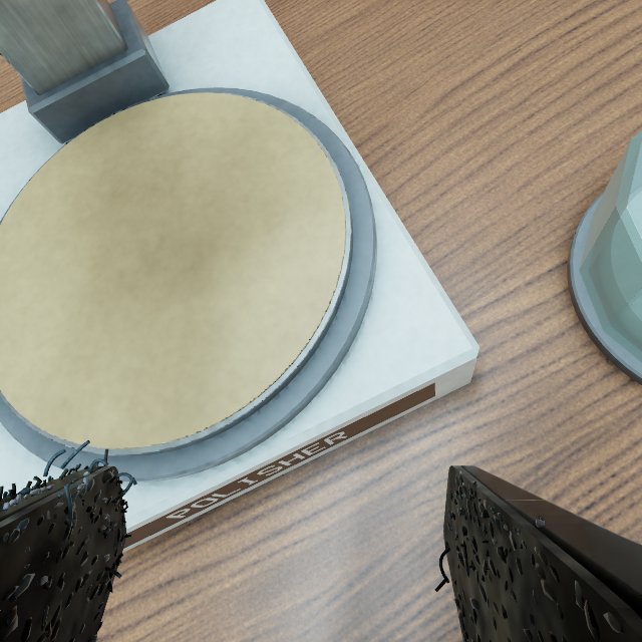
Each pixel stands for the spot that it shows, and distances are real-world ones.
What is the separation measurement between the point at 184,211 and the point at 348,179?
7.2cm

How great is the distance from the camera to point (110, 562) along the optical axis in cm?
7.8

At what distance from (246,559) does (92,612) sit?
159 millimetres

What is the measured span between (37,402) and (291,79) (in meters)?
0.188

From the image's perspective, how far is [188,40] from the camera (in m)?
0.280

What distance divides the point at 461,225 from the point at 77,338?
185mm

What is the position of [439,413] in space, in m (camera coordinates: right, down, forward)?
(0.052, 0.041, 0.224)

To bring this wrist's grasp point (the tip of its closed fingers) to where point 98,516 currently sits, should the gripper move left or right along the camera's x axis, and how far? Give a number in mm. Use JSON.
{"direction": "left", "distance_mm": 27}

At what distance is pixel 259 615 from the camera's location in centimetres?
21.0

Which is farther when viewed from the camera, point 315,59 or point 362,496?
point 315,59

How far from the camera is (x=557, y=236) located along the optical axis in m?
0.242

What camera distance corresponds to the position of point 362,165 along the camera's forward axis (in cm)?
22.7

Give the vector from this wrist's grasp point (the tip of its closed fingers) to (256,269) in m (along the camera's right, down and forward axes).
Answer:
(-0.020, -0.050, 0.118)

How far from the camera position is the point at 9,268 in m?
0.229

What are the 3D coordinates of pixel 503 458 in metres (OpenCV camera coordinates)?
(0.076, 0.058, 0.212)

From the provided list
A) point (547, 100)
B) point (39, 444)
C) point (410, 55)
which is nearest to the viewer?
point (39, 444)

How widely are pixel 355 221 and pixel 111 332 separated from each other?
10.9 cm

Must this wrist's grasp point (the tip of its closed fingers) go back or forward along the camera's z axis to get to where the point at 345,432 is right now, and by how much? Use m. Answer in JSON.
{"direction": "forward", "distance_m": 0.123}

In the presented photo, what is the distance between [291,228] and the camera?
205mm

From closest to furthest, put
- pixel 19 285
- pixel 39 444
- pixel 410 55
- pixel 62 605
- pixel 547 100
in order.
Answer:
pixel 62 605
pixel 39 444
pixel 19 285
pixel 547 100
pixel 410 55

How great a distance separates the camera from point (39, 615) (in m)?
0.059

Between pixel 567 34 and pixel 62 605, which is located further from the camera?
pixel 567 34

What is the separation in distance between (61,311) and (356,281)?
12.5cm

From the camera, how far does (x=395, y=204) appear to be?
10.51 inches

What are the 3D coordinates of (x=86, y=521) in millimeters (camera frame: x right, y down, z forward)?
(-32, 28, 70)

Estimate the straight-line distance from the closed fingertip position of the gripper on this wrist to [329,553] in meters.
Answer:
0.147

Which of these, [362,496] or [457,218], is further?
[457,218]
